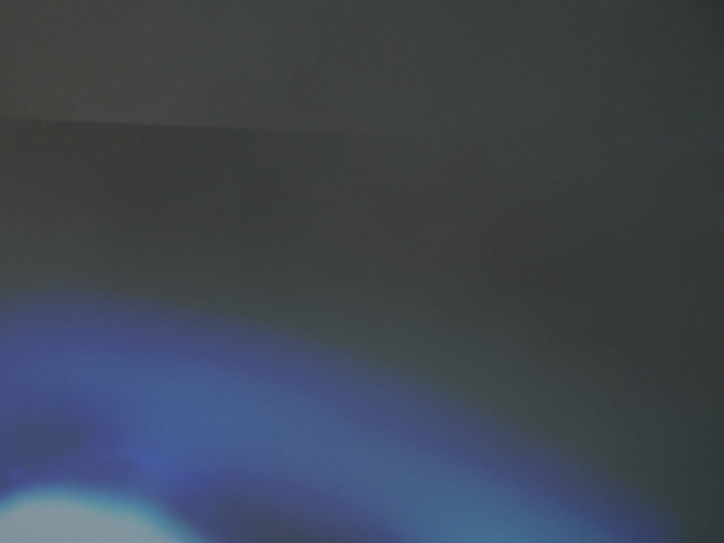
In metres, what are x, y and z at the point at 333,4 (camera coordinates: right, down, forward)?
(-0.013, -0.119, 2.119)

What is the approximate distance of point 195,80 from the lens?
2134mm

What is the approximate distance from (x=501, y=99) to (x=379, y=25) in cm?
6.8

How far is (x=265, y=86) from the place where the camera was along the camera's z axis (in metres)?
2.14

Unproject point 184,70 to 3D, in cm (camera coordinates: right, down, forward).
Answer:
(-7.9, -9.0, 213.1)

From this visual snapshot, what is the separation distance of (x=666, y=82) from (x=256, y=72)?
7.31 inches

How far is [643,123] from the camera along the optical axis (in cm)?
216.2

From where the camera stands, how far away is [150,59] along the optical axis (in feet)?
6.98

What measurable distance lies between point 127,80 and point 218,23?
0.162 ft

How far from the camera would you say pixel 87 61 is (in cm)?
212.5

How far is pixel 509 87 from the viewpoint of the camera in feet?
7.05

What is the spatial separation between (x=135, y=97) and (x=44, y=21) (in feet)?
0.18

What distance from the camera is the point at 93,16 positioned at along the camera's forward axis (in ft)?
6.93

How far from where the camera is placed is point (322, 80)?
84.20 inches

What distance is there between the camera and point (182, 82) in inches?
84.03

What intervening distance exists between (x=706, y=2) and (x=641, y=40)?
0.111 ft

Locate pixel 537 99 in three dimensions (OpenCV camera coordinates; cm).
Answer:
(7.9, -7.8, 215.2)
